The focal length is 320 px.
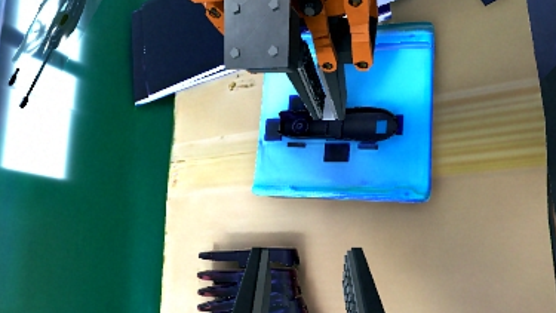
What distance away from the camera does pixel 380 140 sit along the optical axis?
10.15 inches

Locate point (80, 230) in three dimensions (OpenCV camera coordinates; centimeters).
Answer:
(-25.2, 10.1, 42.9)

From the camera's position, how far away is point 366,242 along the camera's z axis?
26.5cm

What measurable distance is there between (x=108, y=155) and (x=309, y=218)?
0.966ft

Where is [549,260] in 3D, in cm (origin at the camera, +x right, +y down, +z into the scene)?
(19.7, 7.6, 20.9)

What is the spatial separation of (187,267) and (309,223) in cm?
14.3

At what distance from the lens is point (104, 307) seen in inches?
14.99

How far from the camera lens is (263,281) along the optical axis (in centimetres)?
11.5

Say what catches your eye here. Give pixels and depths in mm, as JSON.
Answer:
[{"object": "black rectangular panel", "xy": [140, 60], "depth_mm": 439}, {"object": "bagged coiled cable", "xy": [49, 20], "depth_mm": 527}]

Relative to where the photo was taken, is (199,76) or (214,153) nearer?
(214,153)

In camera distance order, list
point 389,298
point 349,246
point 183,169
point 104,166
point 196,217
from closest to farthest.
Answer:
point 389,298, point 349,246, point 196,217, point 183,169, point 104,166

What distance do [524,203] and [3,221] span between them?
65.3cm

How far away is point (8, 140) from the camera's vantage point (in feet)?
1.780

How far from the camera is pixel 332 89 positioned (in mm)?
212

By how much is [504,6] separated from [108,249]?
482 millimetres

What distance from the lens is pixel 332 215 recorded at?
28.4 centimetres

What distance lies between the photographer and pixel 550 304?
20.1 cm

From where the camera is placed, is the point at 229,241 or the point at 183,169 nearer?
the point at 229,241
